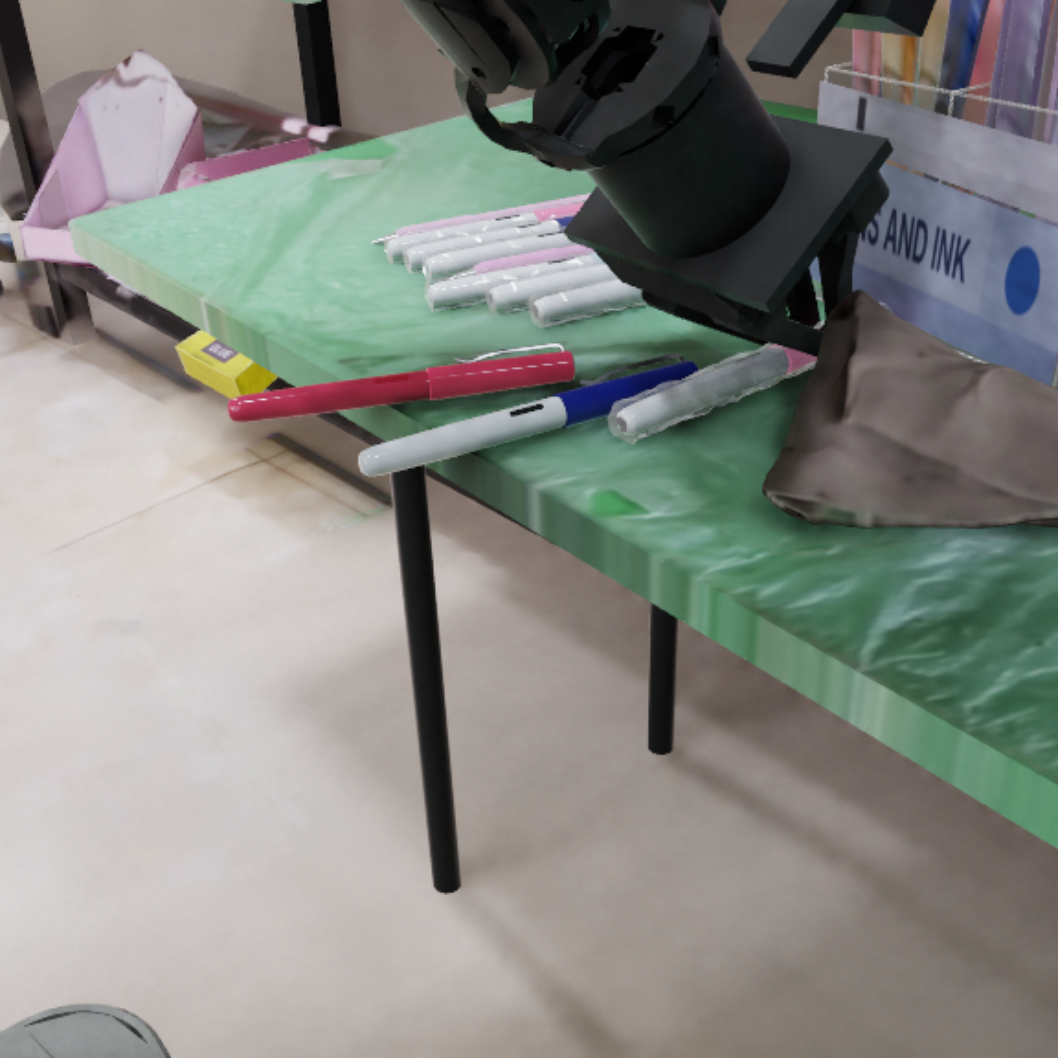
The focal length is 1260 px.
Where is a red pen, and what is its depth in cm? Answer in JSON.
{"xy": [533, 368], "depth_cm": 49.7}
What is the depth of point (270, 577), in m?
1.32
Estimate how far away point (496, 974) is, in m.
0.87
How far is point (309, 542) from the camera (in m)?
1.38
